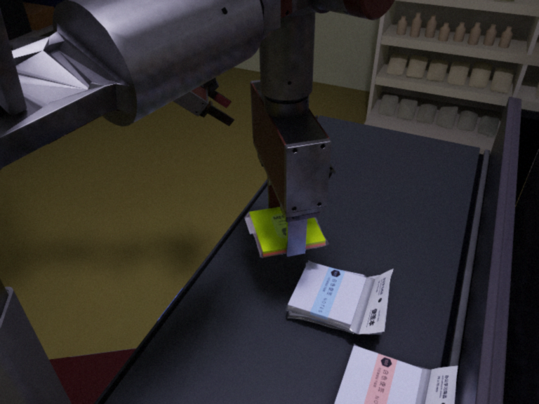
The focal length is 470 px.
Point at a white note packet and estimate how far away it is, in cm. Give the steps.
Location: (348, 299)
Opposite edges: (294, 289), (385, 303)
Size in the image = √((385 - 294)² + (303 - 289)²) = 92 px
Actual size ≈ 10.9 cm
Distance from the camera = focal length × actual size / size in the image = 470 × 10.9 / 92 = 55.7 cm
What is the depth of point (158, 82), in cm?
25.8
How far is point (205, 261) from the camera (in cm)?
66.8
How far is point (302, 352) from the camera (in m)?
0.55
